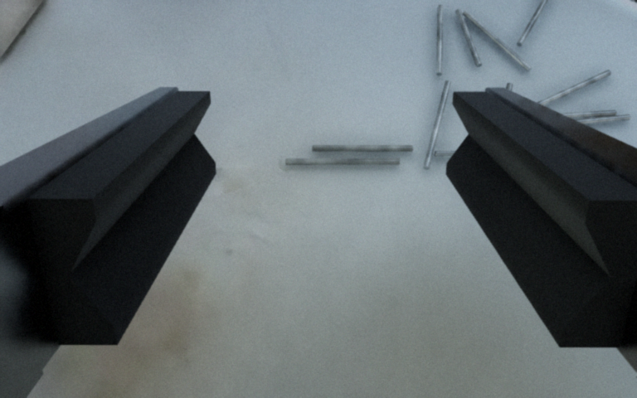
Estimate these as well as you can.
| the thin metal rod seen at (x=391, y=148) depth value | 23.3 cm |
| far object the spot at pixel (x=119, y=293) vs the spot at pixel (x=488, y=118) | The spot at pixel (x=488, y=118) |
| the spot at pixel (x=496, y=123) range from camera | 9.3 cm |
| 3D distance between the thin metal rod seen at (x=391, y=148) and the spot at pixel (x=488, y=118) | 13.7 cm |
| the spot at pixel (x=119, y=293) / the spot at pixel (x=606, y=142) distance | 7.3 cm |
